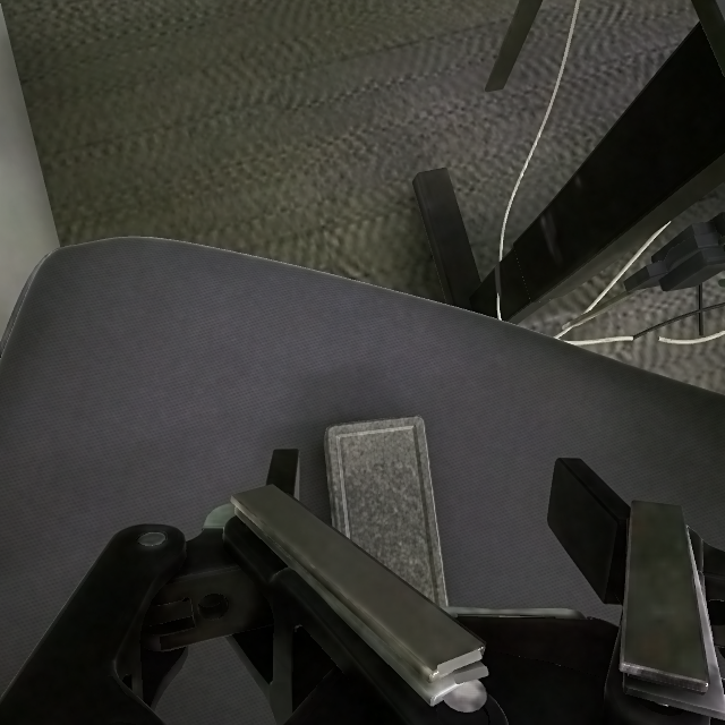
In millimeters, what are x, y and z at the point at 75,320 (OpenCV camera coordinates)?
(-147, -22, 301)

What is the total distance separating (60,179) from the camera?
111.3 centimetres

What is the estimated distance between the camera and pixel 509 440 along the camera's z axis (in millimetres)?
319

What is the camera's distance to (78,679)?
0.254ft

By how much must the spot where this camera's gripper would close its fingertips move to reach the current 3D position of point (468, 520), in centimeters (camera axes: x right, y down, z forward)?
(3.8, 5.0, 13.4)

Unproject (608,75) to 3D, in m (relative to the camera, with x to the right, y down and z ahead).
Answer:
(0.515, -0.601, 1.227)

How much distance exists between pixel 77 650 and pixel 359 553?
4.2 cm

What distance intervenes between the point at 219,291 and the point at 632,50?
128.8cm

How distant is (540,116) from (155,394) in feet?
3.741

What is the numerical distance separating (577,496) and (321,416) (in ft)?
0.586

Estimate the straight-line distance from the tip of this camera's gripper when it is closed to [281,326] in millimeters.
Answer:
167

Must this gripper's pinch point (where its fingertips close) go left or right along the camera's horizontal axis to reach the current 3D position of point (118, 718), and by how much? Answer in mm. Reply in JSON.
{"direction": "left", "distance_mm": 48}

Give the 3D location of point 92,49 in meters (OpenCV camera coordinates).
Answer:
(-0.536, -0.622, 1.165)

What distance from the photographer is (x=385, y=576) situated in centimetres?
8.9

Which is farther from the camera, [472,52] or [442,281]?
[472,52]

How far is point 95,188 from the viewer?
3.654ft

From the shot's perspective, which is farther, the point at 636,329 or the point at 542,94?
the point at 542,94

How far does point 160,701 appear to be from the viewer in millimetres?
279

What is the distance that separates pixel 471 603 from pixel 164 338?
0.210 metres

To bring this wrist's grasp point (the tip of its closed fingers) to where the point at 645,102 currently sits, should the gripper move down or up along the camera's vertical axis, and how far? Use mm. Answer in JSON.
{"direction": "up", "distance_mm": 244}

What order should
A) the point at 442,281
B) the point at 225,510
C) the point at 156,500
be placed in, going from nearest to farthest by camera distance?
the point at 225,510 < the point at 156,500 < the point at 442,281

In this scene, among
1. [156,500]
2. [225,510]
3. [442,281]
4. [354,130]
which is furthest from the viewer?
[354,130]

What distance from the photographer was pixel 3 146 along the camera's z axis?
0.962 m

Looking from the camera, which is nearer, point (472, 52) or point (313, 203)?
point (313, 203)

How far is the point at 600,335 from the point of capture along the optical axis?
112.4 cm

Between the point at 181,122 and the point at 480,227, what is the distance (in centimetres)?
62.0

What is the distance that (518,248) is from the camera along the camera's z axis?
0.784 meters
